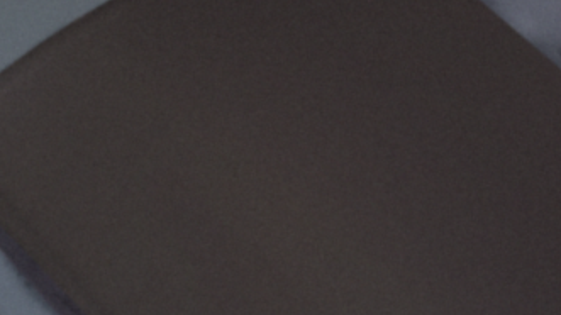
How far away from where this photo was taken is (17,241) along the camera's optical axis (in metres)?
1.640

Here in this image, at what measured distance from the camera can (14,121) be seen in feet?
5.526

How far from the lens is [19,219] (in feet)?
5.407

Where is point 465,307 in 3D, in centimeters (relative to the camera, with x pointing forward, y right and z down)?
(160.2, 12.5, 10.2)

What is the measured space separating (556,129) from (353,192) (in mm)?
151

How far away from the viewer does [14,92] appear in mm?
1696

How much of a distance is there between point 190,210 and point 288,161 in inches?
3.09

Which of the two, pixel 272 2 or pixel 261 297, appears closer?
pixel 261 297

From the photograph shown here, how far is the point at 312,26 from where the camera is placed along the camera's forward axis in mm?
1709

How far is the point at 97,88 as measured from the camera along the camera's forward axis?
1.694 m

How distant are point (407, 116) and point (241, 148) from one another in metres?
0.120

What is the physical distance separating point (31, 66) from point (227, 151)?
163mm

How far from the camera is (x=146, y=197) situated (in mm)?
1651

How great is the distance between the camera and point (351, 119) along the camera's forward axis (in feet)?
5.485

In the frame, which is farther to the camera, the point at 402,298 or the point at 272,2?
the point at 272,2

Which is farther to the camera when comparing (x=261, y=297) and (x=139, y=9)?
(x=139, y=9)

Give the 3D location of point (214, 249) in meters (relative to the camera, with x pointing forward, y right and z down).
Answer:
(1.629, -0.046, 0.064)
